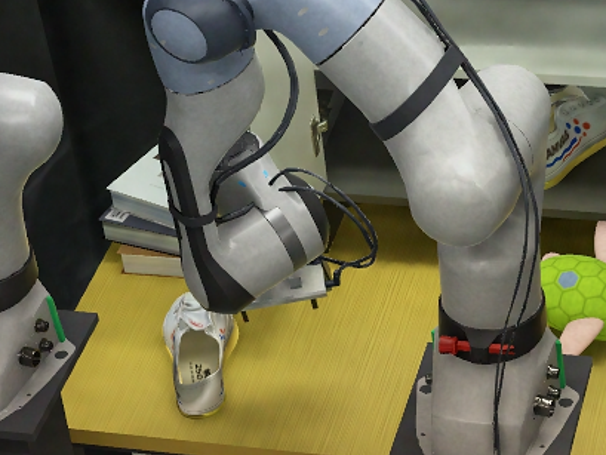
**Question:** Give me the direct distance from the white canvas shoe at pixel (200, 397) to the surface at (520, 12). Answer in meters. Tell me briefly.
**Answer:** Close to 0.73 meters.

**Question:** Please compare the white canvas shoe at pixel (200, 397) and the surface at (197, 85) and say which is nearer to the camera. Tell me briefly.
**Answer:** Looks like the surface at (197, 85).

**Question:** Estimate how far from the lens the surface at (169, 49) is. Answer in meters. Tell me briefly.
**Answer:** It's roughly 2.32 meters from the lens.

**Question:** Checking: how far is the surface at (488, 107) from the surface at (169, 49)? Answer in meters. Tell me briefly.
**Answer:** Somewhere around 0.34 meters.

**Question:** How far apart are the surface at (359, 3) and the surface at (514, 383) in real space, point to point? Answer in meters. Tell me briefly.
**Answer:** Just about 0.46 meters.

